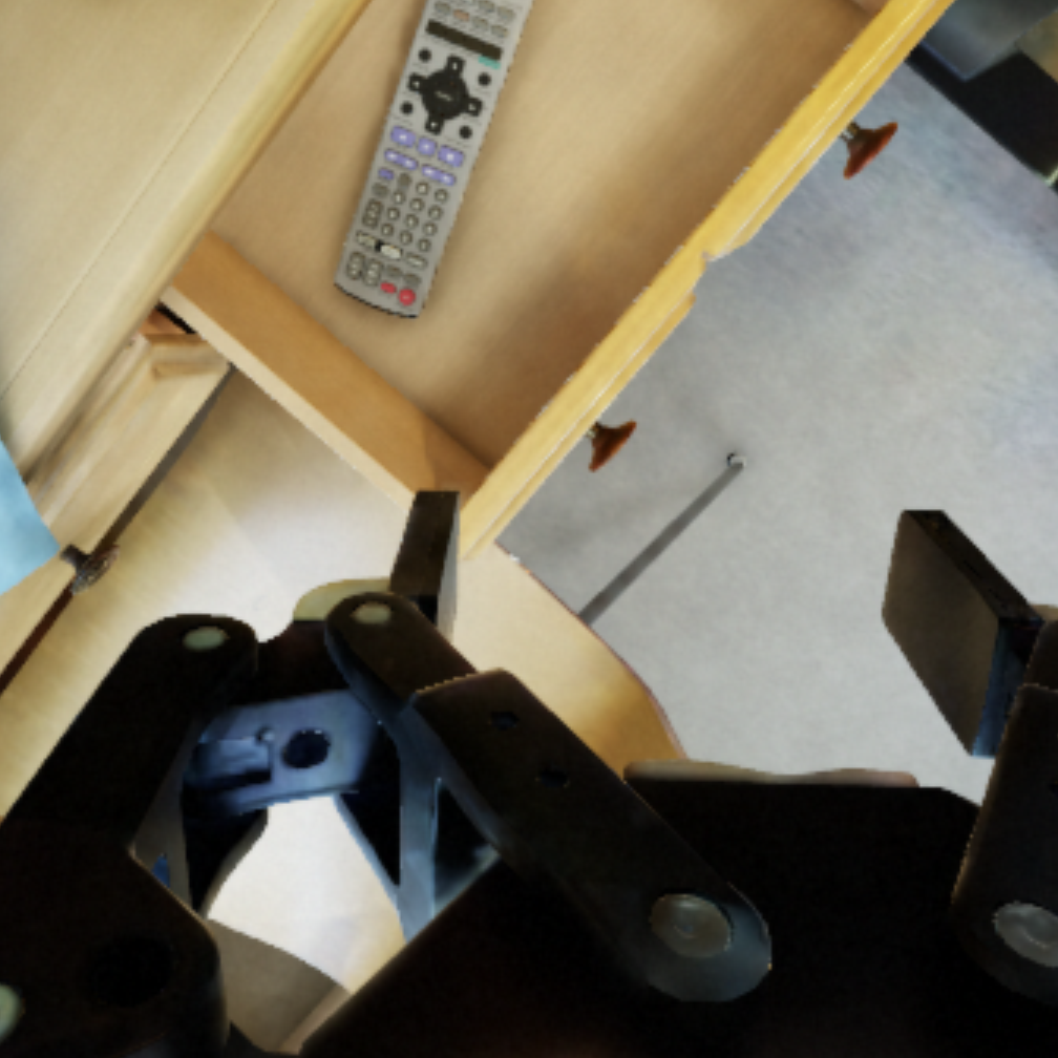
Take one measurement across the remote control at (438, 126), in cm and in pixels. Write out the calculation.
Physical size ≈ 5.1 cm
Edges: (390, 110), (482, 141)
Apparent size = √((482 - 390)² + (141 - 110)²) = 97 px
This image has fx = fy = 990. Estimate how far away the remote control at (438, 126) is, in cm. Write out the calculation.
Distance from the camera = focal length × physical size / apparent size = 990 × 5.1 / 97 = 52.1 cm
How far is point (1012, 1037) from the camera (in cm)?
7.0
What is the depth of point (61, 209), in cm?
38.0
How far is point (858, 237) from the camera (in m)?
1.083
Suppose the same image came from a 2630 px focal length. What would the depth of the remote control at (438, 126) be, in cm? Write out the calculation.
Distance from the camera = focal length × physical size / apparent size = 2630 × 5.1 / 97 = 138.3 cm
